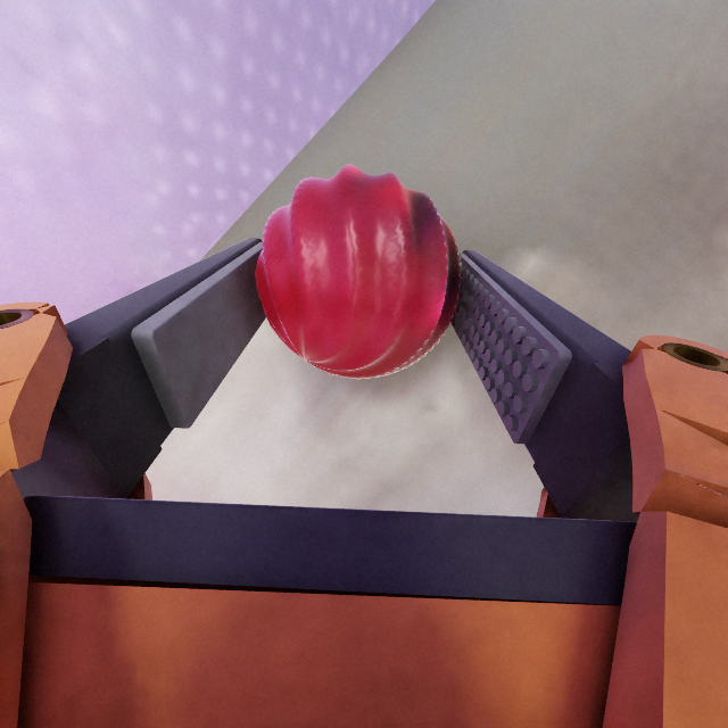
Is the red ornament ball at x=346, y=257 further away from the camera than the surface at x=643, y=563? Answer yes or no.
yes
Depth to the surface at x=446, y=629, please. I need it in mm.
around 16mm
Estimate the distance between the camera and the surface at x=80, y=712. I need it in mm.
around 13mm
So how far is the red ornament ball at x=346, y=257 from the surface at x=367, y=350, in mm?
around 23mm
Where along the depth axis is the surface at x=348, y=357, counting from the camera, in mm?
around 77mm
Checking: how far is the surface at x=367, y=350 from my camera right now, in mm?
around 74mm
